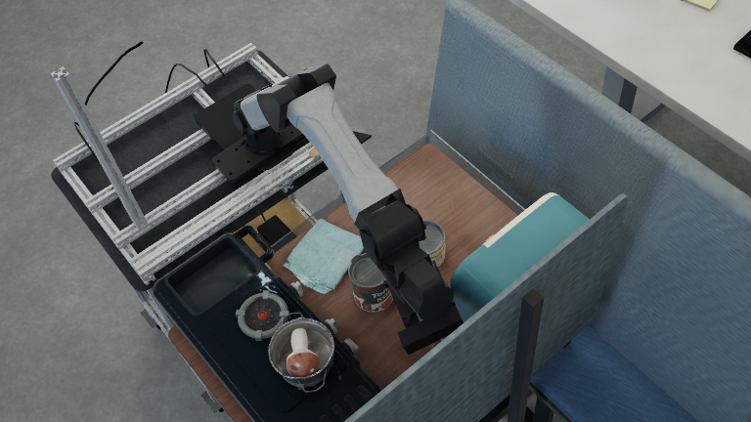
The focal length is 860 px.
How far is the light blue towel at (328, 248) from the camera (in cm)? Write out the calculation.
Actual span ≈ 12.0 cm
Opposite edges: (303, 284), (343, 229)
Span in the image = √((343 - 303)² + (284 - 229)²) = 68 px
Depth = focal length × actual span / span in the image = 860 × 12.0 / 68 = 151.8 cm
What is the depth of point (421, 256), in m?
1.152
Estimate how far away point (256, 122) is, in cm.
143.4
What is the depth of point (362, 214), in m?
1.125
